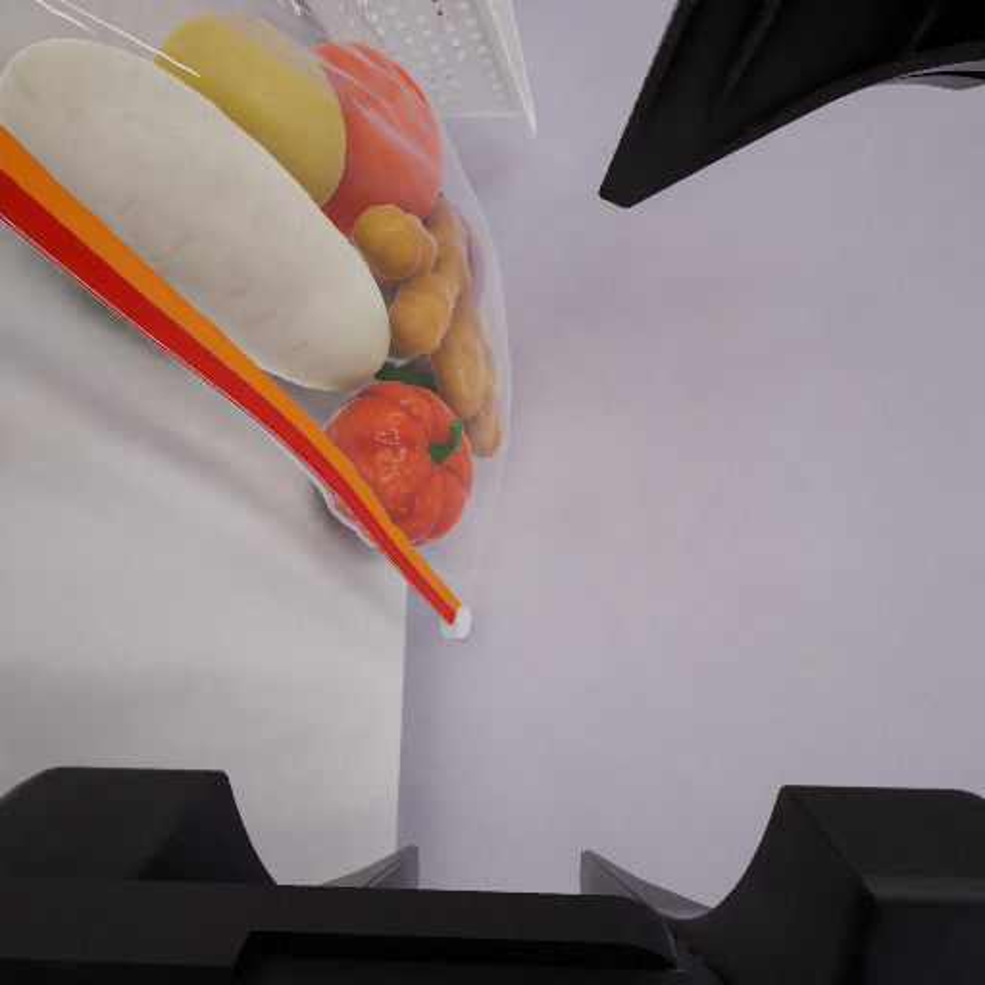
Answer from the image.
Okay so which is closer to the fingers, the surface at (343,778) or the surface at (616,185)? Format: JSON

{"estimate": "surface at (343,778)"}

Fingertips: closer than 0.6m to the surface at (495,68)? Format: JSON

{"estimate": true}

